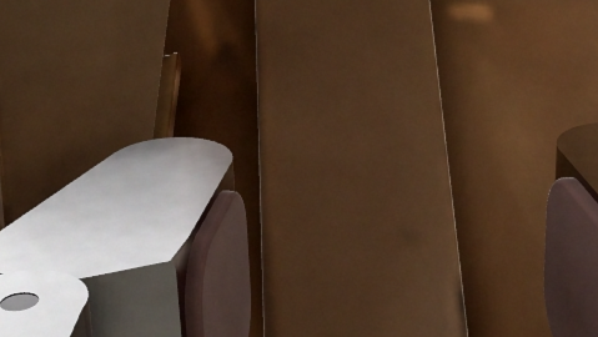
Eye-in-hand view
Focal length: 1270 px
With the point at (187,224) set to zero depth, the dark brown wood block at (341,252) sits at 2.5 in.
The range from the camera to the point at (190,317) is 7.1 in.
Between the point at (336,50) and the point at (81,86), the nearer to the camera turns out to be the point at (81,86).
